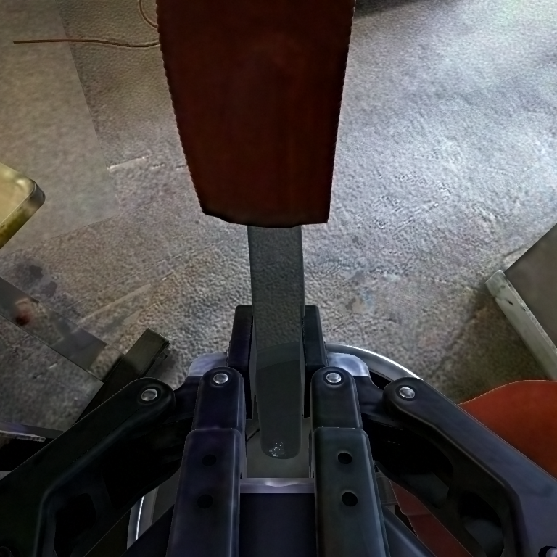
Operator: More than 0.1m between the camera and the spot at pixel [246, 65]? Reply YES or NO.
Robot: NO
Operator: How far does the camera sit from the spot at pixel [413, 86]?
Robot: Around 1.49m
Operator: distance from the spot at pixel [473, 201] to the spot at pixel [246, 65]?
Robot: Around 1.36m
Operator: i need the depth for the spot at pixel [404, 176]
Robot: Around 1.34m
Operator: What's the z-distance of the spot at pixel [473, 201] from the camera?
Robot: Around 1.29m
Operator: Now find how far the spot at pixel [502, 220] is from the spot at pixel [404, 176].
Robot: Around 0.32m
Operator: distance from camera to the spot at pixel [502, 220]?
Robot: Around 1.26m
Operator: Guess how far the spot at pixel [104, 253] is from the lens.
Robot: Around 1.25m
